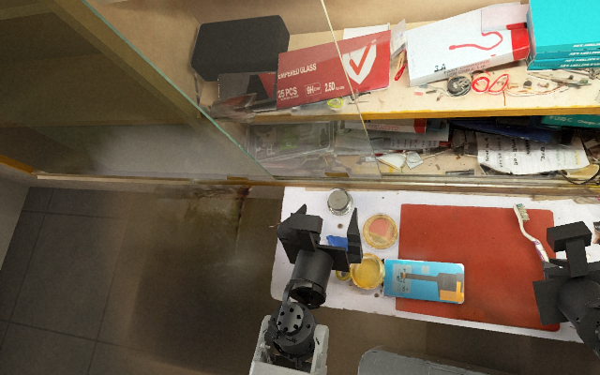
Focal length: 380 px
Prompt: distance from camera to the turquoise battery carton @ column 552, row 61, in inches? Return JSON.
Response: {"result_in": 18.4}

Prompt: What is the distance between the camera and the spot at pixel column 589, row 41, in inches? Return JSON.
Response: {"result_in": 16.8}

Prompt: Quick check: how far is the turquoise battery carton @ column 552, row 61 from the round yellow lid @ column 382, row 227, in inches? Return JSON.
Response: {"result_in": 15.1}

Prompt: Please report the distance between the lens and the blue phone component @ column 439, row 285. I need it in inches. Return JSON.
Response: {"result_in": 26.3}

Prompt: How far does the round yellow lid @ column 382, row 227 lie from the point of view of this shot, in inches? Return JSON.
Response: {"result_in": 29.0}

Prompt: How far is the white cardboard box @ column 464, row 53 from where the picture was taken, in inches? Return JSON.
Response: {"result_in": 20.3}

